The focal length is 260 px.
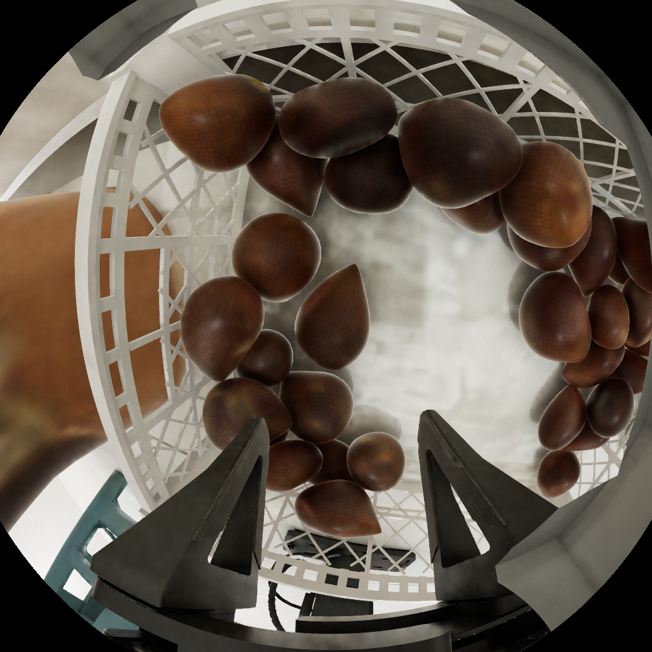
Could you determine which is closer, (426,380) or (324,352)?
(324,352)

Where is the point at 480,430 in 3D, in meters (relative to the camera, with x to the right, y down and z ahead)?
(0.140, 0.094, 0.194)

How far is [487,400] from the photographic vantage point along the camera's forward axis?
0.609ft

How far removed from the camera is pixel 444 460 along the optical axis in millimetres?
69

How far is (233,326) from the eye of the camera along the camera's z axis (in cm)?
13.1

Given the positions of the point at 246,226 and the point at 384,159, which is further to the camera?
the point at 246,226

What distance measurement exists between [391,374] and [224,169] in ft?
0.579

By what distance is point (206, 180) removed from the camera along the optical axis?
0.424ft

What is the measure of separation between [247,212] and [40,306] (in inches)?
6.46

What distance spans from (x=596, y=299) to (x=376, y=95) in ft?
0.629

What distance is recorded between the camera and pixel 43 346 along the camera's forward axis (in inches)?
3.55

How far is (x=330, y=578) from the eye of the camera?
23.1cm

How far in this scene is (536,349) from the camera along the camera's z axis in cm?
13.5

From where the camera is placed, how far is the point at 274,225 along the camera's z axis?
5.33 inches

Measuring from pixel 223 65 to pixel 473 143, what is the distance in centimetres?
12.7

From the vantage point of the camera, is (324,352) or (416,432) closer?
(324,352)

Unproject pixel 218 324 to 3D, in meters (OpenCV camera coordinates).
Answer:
(-0.056, -0.001, 0.128)
